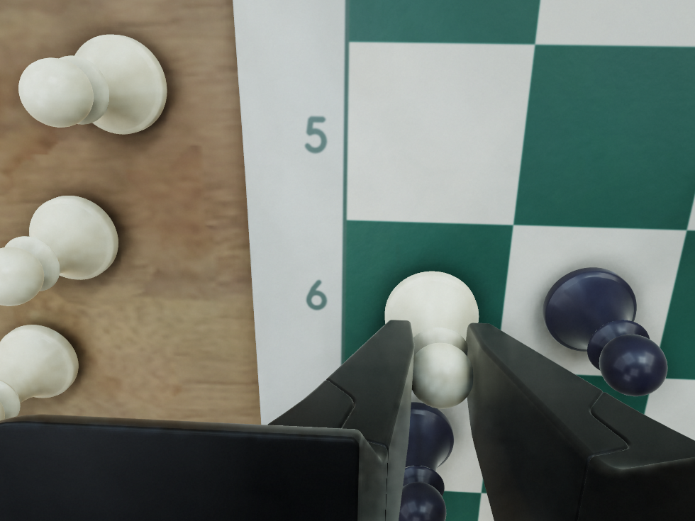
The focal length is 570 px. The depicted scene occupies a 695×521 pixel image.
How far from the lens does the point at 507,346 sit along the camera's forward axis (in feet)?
0.305

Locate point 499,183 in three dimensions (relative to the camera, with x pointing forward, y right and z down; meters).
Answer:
(0.127, 0.034, -0.017)

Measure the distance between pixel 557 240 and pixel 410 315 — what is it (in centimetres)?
4.0

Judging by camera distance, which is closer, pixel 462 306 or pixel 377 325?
pixel 462 306

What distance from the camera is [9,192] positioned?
0.137 meters

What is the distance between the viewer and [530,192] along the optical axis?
0.127m

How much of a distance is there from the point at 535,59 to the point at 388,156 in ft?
0.117

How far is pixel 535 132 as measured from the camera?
122 mm

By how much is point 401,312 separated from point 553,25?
66 mm

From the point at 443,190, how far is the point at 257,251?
0.046 metres

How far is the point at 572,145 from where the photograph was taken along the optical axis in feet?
0.403

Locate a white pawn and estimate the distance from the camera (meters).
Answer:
(71, 90), 0.096 meters

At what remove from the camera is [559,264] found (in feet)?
0.434

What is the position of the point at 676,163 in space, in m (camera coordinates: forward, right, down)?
(0.123, 0.071, -0.021)

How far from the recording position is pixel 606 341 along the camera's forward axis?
0.368 ft

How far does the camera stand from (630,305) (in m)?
0.126

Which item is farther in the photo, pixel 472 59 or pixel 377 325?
pixel 377 325
